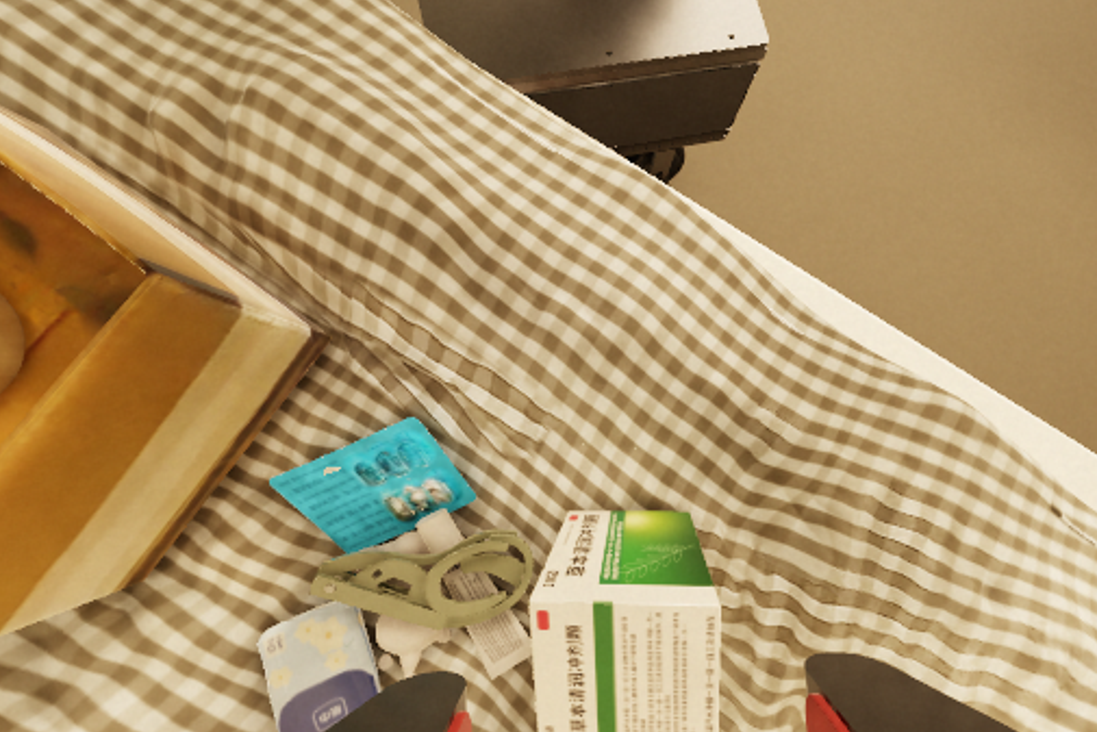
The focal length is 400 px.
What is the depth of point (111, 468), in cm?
17.0
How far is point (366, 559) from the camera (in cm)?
22.7
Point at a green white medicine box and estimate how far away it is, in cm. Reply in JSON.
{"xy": [635, 620], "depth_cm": 15.0}
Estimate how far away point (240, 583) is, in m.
0.24
